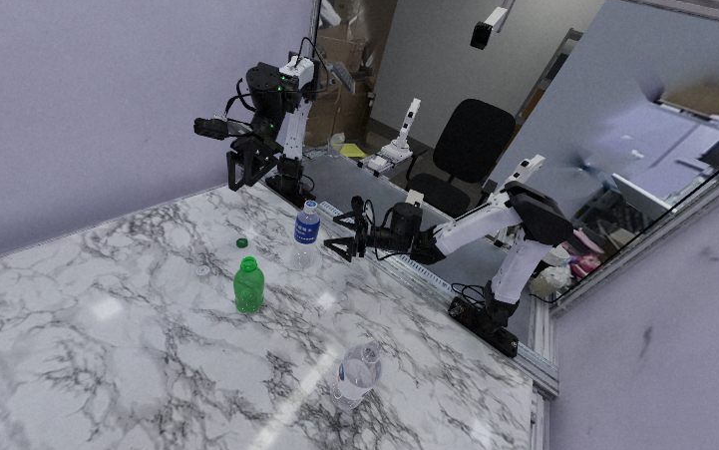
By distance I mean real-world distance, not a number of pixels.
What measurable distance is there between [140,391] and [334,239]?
1.426ft

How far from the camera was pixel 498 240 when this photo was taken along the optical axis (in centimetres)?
105.6

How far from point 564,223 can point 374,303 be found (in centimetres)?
47.1

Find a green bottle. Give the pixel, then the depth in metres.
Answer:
[250,279], 0.519 metres

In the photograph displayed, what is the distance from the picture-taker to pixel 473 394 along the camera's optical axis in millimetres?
583

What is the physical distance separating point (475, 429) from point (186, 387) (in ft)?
1.89

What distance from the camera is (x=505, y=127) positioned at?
1.74 metres

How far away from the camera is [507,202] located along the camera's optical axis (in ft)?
1.58

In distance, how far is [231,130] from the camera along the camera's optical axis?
1.624 feet

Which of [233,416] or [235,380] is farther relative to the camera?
[235,380]

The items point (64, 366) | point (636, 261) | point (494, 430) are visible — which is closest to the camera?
point (64, 366)

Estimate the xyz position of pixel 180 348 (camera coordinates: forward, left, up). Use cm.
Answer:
(51.0, 35.1, -24.3)

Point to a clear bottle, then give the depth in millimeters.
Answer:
[304,249], 676 millimeters

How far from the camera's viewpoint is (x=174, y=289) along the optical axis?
0.59m

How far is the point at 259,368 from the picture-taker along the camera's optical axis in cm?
51.7

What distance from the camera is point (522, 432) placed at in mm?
549

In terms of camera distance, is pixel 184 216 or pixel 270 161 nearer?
pixel 270 161

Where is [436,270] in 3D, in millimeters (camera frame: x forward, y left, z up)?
(865, -269, -156)
